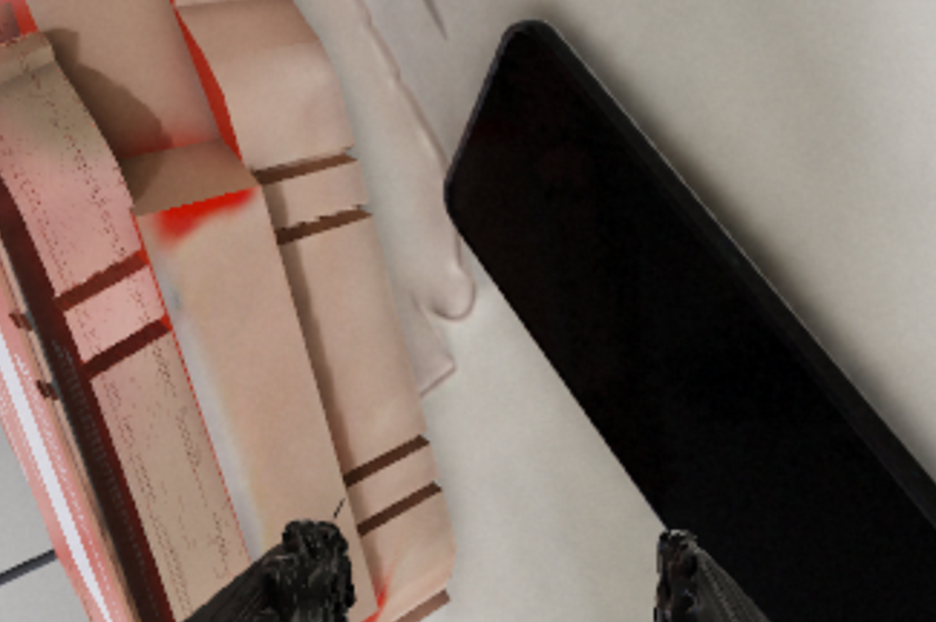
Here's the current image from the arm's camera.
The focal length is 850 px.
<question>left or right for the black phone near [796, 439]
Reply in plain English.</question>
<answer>For alignment with the black phone, the direction of travel is right.</answer>
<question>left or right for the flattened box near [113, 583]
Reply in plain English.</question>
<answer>For alignment with the flattened box near [113, 583], the direction of travel is left.</answer>
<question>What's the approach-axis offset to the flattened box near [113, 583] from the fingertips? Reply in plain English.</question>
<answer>The approach depth from the fingertips to the flattened box near [113, 583] is about 0.114 meters.</answer>
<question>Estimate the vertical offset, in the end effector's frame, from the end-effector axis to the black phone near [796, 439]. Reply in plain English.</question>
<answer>The gripper's vertical error to the black phone near [796, 439], expressed in its own frame, is 0.039 meters down.</answer>
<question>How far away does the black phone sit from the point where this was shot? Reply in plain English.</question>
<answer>The picture puts the black phone at a depth of 0.178 meters.</answer>
